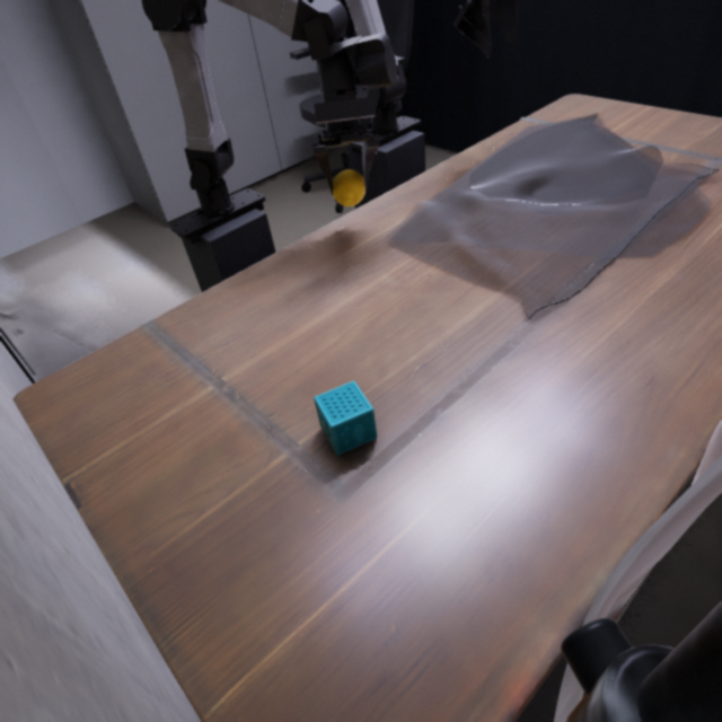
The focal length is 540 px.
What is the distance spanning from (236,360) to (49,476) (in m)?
0.283

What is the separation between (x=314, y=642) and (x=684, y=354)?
570 millimetres

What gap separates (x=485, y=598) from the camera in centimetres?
49.7

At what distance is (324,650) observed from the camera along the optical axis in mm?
479

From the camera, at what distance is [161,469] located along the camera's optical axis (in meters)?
0.650

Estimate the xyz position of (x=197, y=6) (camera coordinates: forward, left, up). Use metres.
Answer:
(0.871, 0.265, 0.577)

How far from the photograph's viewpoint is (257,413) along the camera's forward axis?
70.1 cm

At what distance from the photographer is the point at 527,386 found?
2.244 feet

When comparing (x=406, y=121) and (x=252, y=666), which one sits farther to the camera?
(x=406, y=121)

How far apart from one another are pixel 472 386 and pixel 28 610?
54.8 centimetres

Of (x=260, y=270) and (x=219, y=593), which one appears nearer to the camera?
(x=219, y=593)

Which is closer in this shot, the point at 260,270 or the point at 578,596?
the point at 578,596

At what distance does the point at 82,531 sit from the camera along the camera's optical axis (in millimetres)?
548

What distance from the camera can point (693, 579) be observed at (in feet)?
4.354

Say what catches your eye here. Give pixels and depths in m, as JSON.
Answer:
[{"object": "yellow lemon", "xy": [346, 185], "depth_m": 0.930}, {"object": "teal block", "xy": [348, 414], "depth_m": 0.610}, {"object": "translucent sheet", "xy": [525, 248], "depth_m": 0.906}]

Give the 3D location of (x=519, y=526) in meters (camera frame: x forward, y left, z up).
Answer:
(0.545, -0.161, -0.168)

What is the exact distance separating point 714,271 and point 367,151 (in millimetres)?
570

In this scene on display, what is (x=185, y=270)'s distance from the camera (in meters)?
2.675
